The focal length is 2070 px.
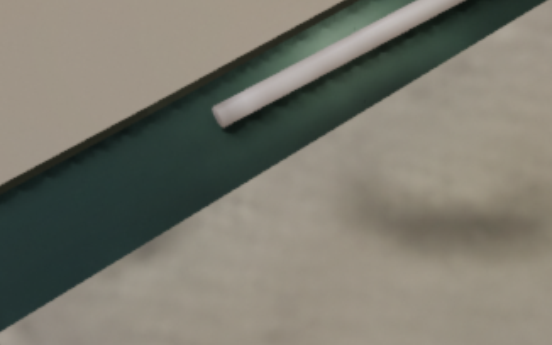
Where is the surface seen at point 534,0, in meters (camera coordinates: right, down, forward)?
(0.051, -0.034, 0.404)

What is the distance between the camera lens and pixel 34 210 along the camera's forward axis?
0.383 meters

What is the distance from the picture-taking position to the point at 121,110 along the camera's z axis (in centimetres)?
38.9

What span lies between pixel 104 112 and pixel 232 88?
25 mm

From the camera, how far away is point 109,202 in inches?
15.09

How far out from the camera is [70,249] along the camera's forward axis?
37.8cm

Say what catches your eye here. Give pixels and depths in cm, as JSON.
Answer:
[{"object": "thin white rod", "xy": [332, 61], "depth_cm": 39.3}]

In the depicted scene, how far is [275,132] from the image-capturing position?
1.279ft

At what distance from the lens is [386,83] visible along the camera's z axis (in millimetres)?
395

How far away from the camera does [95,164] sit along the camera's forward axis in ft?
1.271

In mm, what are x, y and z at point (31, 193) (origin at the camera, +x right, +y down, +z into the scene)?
(-45, 4, 384)

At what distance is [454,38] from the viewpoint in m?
0.400
